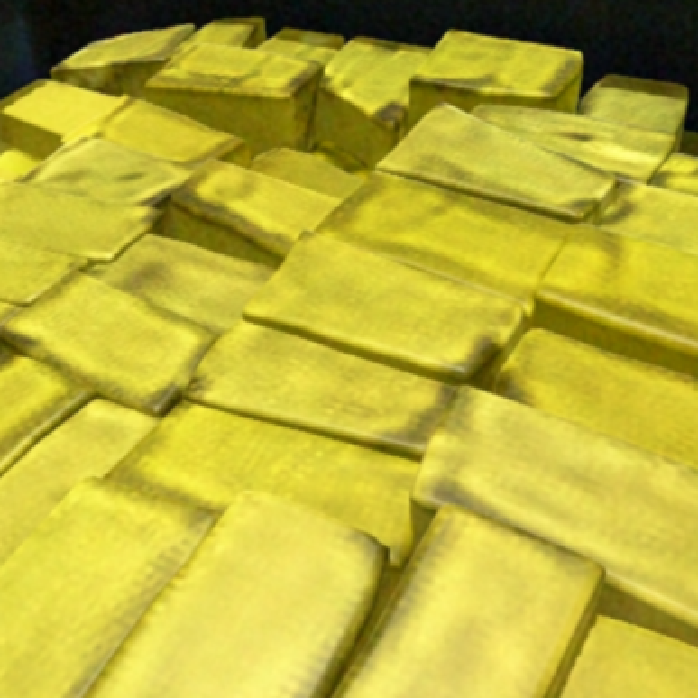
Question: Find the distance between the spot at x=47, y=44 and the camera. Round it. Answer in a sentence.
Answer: The depth is 10 in.

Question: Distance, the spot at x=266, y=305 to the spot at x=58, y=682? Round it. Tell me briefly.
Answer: About 3 in, straight-line.

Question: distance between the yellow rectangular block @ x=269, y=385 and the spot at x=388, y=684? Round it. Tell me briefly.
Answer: Just about 2 in.

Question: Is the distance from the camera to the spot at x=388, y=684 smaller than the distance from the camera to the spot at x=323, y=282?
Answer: yes

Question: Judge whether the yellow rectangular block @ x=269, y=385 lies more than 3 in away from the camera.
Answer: yes

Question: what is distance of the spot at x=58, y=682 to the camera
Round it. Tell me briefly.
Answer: Roughly 4 in from the viewpoint.

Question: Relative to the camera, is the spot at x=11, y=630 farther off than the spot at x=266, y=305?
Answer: no

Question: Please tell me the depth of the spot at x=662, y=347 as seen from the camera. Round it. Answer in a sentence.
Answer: I'd say 5 in.

